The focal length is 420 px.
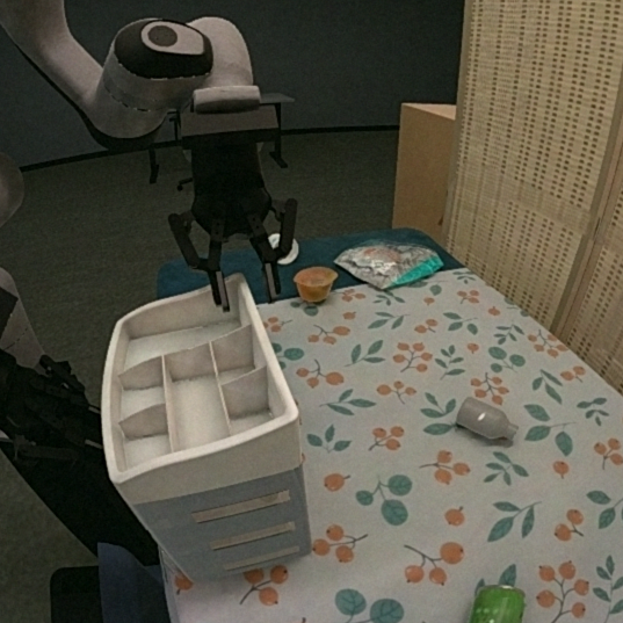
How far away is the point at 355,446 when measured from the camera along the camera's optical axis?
1.847ft

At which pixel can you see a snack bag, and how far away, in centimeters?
[415,263], 93.4 centimeters

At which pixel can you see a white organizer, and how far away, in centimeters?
[237, 473], 30.2 centimeters

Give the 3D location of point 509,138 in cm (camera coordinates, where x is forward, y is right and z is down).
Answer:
(92.8, 50.7, -44.1)

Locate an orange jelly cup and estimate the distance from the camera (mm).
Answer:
(313, 283), 812 mm

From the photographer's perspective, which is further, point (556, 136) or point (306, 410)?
point (556, 136)

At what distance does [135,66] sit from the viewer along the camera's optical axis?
0.335m

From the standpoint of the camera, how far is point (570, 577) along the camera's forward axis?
36.0 cm

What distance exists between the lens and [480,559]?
0.405m

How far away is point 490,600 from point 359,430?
305 mm

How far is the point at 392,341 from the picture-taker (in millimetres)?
747

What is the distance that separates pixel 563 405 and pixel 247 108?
0.626 m

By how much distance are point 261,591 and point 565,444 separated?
460 millimetres

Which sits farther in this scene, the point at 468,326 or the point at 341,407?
the point at 468,326

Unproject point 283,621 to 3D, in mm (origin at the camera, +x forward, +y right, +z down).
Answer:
(365, -40, 331)

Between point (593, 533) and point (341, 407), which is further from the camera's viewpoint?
point (341, 407)

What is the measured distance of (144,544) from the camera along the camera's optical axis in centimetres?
79.7

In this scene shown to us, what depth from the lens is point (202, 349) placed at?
384mm

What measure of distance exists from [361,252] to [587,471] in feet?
2.228

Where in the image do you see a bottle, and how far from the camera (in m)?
(494, 427), 0.527 m

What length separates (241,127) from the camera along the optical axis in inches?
13.84
